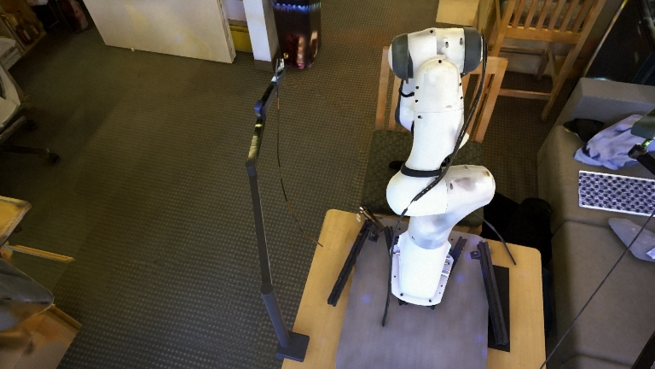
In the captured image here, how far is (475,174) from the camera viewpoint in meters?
0.979

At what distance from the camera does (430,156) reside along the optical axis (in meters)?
0.948

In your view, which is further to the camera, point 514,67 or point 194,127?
point 514,67

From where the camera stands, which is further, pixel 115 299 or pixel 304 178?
pixel 304 178

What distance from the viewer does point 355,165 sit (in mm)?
2648

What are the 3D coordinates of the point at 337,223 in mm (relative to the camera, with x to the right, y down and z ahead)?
(33, 129, 1422)

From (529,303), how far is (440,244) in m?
0.356

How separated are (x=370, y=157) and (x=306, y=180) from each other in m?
0.871

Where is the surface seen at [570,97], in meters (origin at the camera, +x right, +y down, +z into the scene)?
(1.247, -0.443, 2.182)

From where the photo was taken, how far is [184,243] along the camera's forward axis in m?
2.350

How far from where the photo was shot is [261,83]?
312.6cm

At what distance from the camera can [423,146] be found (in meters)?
0.955

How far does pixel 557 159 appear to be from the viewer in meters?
2.077

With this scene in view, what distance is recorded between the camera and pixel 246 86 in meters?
3.107

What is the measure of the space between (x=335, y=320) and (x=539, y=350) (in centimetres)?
56.0

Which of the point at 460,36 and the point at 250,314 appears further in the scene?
the point at 250,314

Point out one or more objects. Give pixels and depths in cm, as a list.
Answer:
- wooden chair [582,20]: 227.1 cm
- chequered board [618,190]: 192.8 cm

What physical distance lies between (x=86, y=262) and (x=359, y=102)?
1.938 meters
